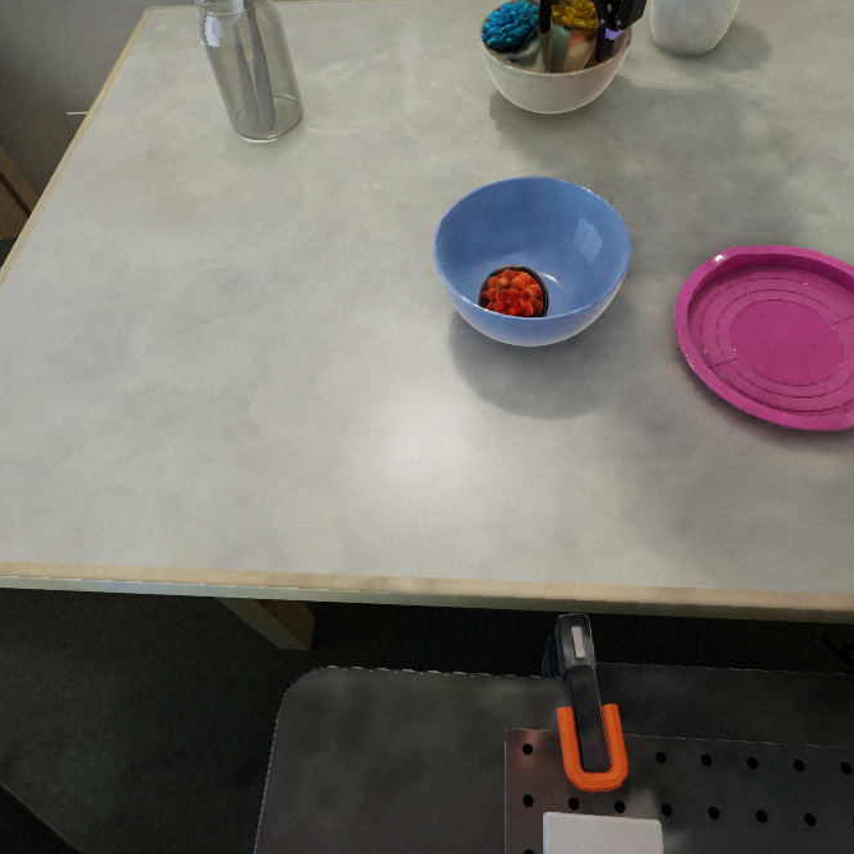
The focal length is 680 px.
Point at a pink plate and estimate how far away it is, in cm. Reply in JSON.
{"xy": [781, 319], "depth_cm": 54.8}
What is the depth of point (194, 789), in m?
1.051
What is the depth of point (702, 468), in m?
0.483
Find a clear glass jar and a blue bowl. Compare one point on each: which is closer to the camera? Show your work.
Clear glass jar: pixel (272, 89), depth ~ 68.0 cm
Blue bowl: pixel (557, 245), depth ~ 58.7 cm
Comparison: 58.7 < 68.0
Closer to the camera: blue bowl
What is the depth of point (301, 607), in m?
1.101
